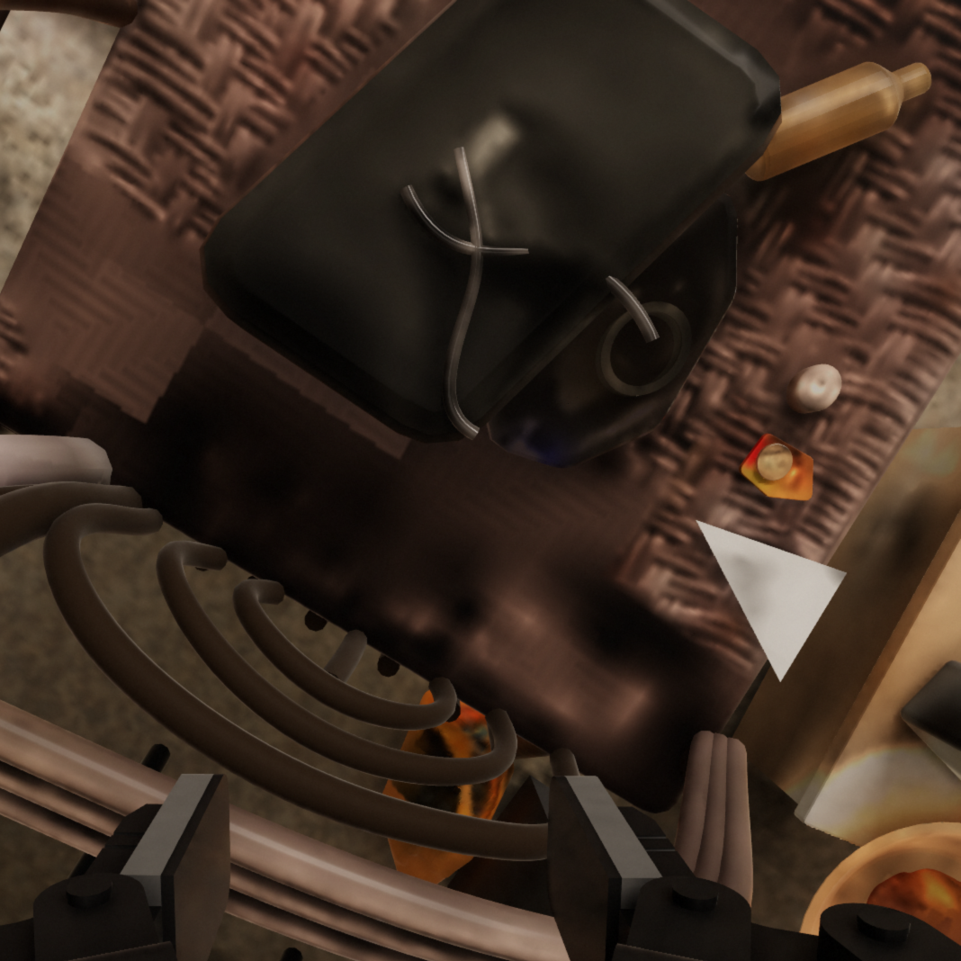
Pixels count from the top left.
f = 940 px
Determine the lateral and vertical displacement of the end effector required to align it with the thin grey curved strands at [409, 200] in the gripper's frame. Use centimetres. 1.1 to the right, 16.5 up
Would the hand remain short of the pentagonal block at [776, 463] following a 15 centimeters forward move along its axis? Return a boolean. true
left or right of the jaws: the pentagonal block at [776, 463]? right
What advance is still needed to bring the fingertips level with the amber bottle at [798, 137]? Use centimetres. 34.5
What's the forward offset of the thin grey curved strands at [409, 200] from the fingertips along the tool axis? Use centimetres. 30.1
